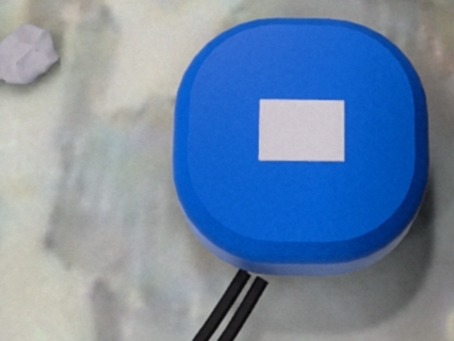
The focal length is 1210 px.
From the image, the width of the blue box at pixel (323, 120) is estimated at 73 mm.
